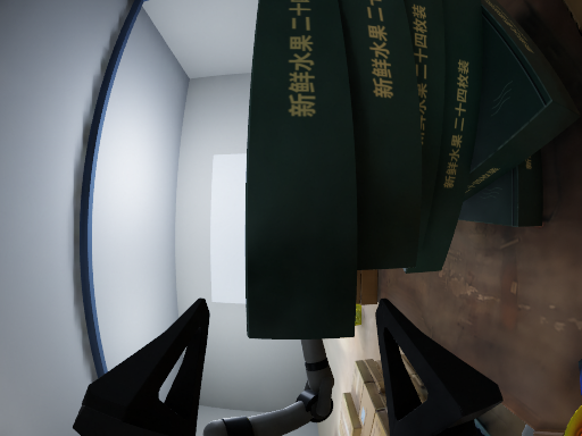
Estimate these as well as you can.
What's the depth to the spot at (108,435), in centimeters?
I'd say 4.2cm.
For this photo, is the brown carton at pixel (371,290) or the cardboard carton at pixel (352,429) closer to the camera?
Should be the brown carton.
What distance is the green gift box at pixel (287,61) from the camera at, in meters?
I'd estimate 0.156m.
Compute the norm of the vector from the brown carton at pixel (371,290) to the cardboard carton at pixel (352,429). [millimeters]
Roughly 1277mm.
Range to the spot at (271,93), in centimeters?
15.4cm or so.
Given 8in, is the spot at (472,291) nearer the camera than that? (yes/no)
no
